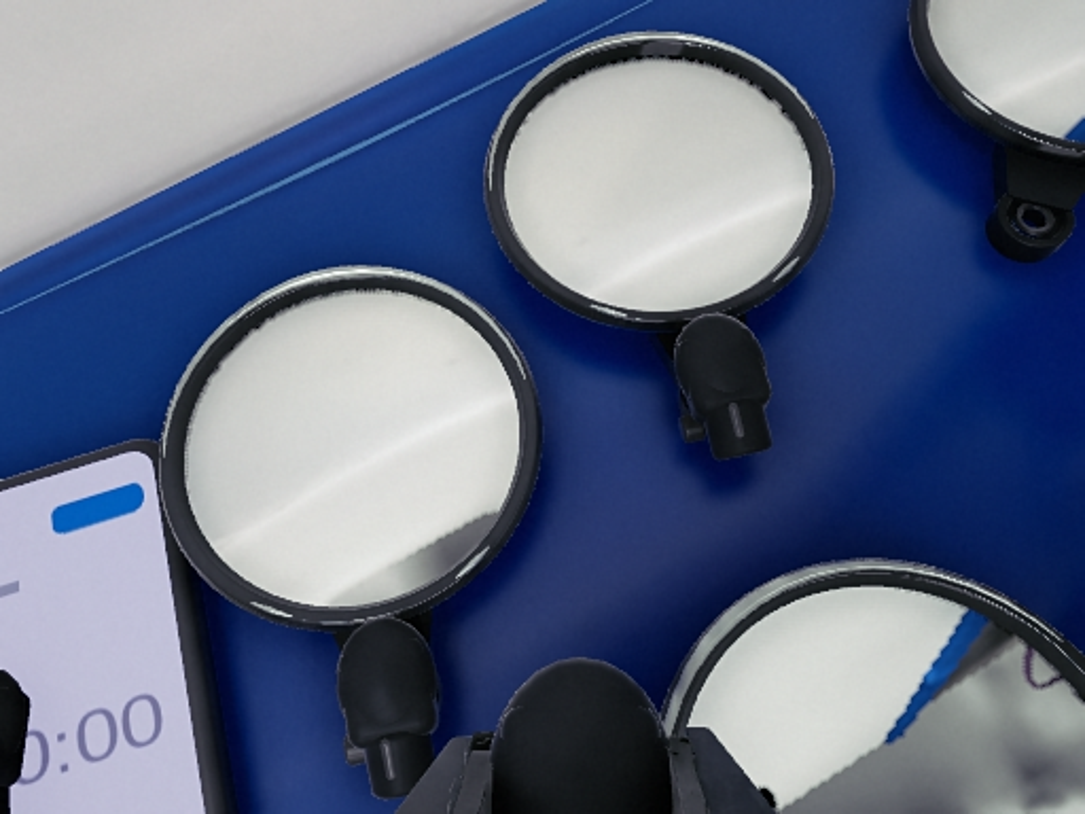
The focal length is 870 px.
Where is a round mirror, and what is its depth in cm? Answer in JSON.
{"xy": [420, 454], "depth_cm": 18.0}
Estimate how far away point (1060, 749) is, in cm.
13.9
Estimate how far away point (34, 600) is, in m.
0.178
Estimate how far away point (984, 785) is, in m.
0.137
